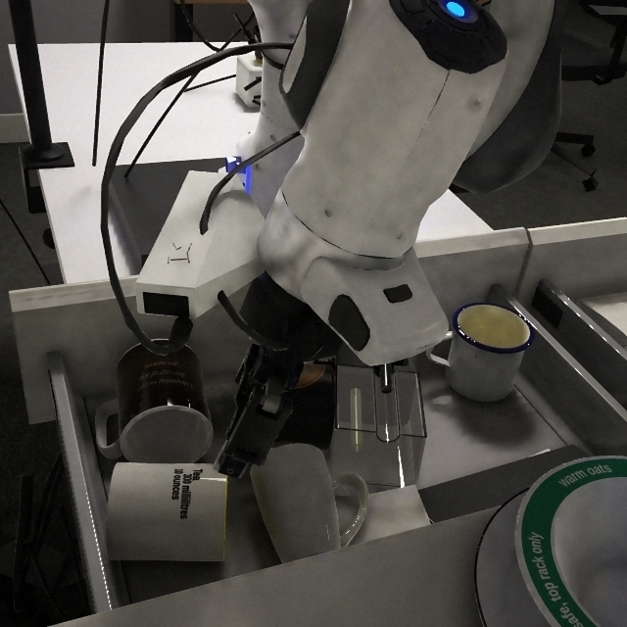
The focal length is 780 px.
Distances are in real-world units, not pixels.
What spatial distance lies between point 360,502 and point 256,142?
0.473 meters

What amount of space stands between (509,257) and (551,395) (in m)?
0.180

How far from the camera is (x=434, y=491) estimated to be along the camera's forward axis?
76.8 centimetres

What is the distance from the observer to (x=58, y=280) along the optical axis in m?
1.681

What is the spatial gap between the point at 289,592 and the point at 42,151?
91.0cm

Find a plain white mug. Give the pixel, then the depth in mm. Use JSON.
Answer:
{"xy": [310, 503], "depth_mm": 671}

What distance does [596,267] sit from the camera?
1.022 meters

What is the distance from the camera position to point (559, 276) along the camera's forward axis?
3.300 feet

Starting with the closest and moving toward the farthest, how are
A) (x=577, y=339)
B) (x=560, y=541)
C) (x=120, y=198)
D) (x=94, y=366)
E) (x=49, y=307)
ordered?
(x=560, y=541) → (x=49, y=307) → (x=94, y=366) → (x=577, y=339) → (x=120, y=198)

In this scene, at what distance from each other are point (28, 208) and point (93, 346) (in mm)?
462

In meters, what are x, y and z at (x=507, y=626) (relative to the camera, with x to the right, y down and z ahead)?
(0.105, 0.170, 0.425)

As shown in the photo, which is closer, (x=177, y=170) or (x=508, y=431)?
(x=508, y=431)

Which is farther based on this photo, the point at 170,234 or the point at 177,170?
the point at 177,170

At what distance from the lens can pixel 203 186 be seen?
1.693 feet

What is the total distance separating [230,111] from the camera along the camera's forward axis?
1.408 m

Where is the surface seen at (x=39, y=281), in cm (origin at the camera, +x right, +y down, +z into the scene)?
(-77.8, -9.0, 222.4)

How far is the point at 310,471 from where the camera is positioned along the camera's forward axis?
0.691 meters

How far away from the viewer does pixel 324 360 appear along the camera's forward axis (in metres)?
0.930
